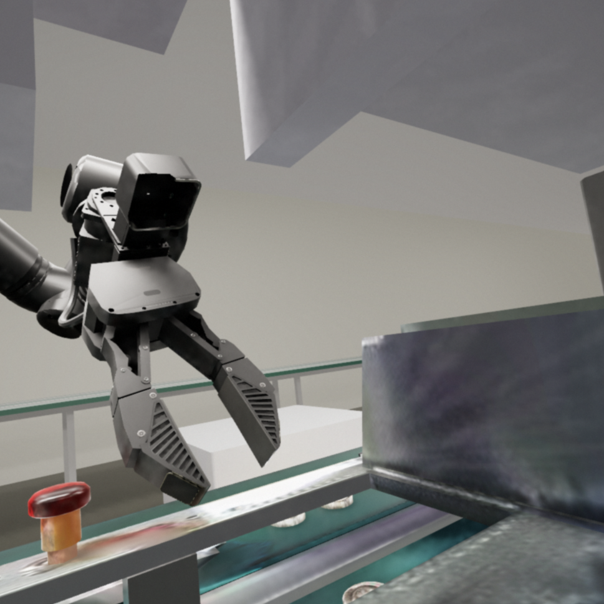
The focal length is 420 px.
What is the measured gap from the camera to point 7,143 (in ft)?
0.535

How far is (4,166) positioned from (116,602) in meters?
0.285

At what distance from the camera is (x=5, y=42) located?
132 millimetres

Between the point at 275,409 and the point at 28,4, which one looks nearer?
the point at 28,4

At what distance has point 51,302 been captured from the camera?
1.960ft

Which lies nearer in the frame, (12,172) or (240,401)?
(12,172)

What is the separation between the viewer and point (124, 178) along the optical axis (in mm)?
294

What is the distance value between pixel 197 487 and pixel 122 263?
0.583 ft

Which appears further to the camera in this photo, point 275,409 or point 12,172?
point 275,409

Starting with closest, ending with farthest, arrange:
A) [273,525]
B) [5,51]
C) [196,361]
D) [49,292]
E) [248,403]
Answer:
[5,51] < [248,403] < [196,361] < [273,525] < [49,292]

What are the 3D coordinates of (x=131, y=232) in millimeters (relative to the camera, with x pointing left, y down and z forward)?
(132, -53, 320)

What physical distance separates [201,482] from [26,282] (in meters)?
0.494

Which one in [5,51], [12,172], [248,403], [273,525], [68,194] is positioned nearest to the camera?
[5,51]

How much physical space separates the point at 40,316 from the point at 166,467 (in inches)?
18.26

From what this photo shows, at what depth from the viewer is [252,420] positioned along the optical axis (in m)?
0.299

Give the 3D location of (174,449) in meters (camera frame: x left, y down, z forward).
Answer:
(0.078, 0.089, 0.255)

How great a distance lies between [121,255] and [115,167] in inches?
6.33

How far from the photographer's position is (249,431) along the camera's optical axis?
0.304m

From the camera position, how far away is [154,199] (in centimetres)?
33.1

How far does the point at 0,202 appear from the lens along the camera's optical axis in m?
0.217

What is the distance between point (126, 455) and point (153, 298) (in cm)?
11.3

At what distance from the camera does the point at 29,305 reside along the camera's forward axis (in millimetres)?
605

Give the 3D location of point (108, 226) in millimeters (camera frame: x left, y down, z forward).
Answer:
(156, -60, 335)
